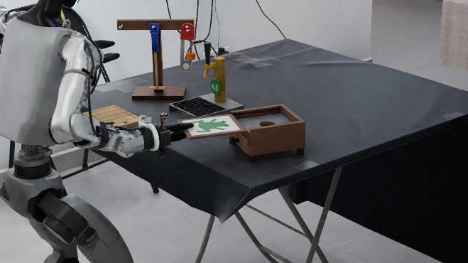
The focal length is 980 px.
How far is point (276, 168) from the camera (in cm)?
233.6
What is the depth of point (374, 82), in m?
2.921
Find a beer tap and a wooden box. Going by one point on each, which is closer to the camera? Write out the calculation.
Beer tap: pixel (216, 102), depth ≈ 271.9 cm
Wooden box: pixel (283, 131), depth ≈ 236.4 cm
Compare the depths: 236.4 < 271.9
Closer: wooden box
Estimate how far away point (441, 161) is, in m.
2.992
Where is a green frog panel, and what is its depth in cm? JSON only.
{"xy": [200, 129], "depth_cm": 236.5}
